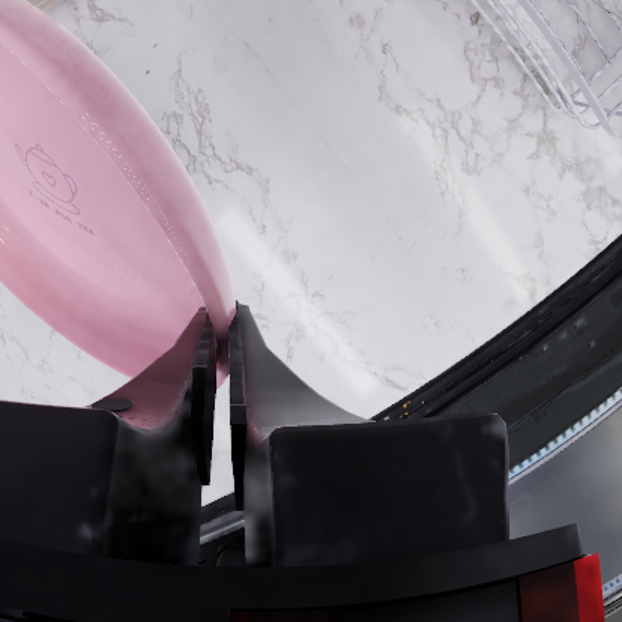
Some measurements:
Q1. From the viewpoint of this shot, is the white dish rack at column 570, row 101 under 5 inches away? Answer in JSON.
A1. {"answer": false}

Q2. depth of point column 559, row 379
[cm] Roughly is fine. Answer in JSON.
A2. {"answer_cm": 42}

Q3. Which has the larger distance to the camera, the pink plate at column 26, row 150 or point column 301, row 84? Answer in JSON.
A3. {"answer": "point column 301, row 84"}

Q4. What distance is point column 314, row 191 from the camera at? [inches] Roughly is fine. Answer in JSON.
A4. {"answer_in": 14}

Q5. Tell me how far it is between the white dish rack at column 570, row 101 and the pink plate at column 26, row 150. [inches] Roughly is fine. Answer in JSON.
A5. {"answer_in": 12}

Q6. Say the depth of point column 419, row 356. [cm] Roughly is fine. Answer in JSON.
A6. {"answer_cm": 41}

